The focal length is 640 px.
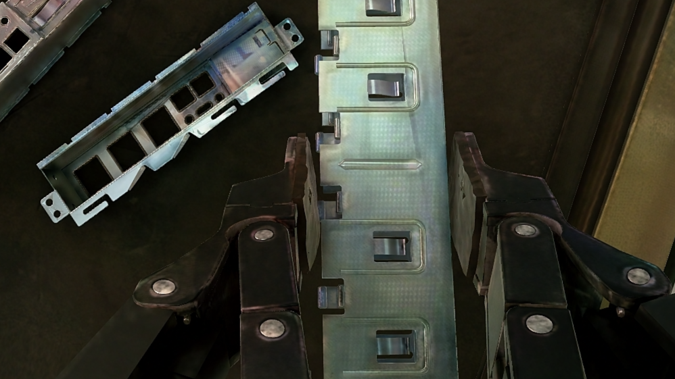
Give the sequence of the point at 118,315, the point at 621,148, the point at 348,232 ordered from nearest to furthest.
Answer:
1. the point at 118,315
2. the point at 348,232
3. the point at 621,148

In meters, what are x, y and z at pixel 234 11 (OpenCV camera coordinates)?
(-0.050, -0.087, 0.310)

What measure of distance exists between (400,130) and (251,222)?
0.050 metres

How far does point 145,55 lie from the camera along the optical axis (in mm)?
312

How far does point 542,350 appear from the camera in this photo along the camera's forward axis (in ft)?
0.306

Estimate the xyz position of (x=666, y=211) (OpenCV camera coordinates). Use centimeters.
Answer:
(15.4, 1.0, 29.6)

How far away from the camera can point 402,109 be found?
159mm

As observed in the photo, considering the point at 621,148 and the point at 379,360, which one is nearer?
the point at 379,360

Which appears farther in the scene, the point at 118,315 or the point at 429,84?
the point at 429,84

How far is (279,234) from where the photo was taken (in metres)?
0.122

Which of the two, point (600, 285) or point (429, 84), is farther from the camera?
point (429, 84)

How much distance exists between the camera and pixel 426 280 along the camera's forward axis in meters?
0.150

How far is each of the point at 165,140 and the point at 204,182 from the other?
2.8 cm

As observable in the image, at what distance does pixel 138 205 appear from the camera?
0.314 m

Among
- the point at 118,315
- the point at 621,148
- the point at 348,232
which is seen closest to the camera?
the point at 118,315

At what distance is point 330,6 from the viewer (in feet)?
0.542

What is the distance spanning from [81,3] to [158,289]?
0.232 meters

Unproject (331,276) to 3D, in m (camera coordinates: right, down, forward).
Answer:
(-0.001, 0.021, 0.151)

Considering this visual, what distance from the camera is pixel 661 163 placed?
0.972 feet

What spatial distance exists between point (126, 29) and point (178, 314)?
242 mm

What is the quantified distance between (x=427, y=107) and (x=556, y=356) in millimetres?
81

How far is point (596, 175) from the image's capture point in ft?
0.991

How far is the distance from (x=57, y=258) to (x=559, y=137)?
9.91 inches
